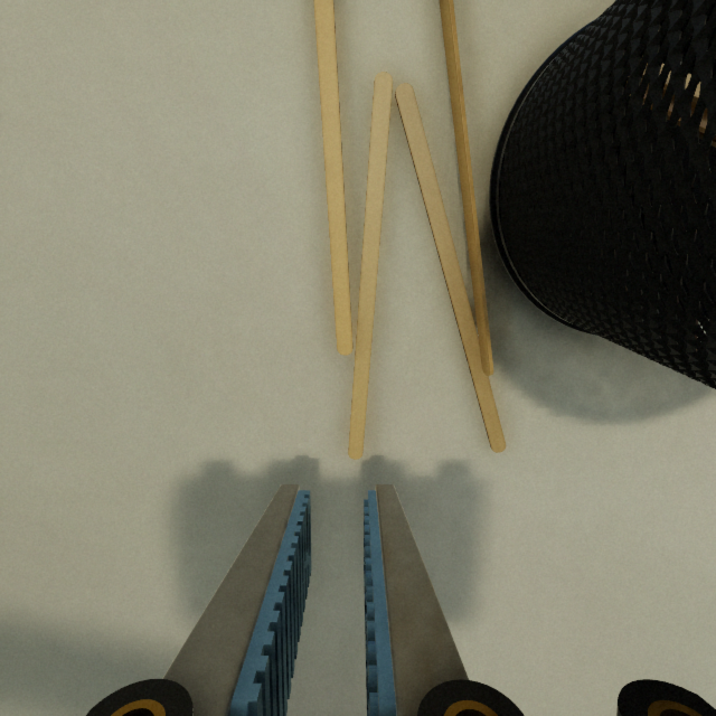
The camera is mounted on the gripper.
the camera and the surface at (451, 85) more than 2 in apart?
Yep.

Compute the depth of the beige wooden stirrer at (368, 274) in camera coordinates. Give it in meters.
The depth is 0.123 m.

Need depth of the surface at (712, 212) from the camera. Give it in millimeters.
Depth: 117 mm.

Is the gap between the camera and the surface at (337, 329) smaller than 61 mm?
Nope.

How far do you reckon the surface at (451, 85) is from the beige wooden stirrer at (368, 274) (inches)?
2.0 in

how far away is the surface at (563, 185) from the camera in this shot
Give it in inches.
About 3.0 in from the camera.

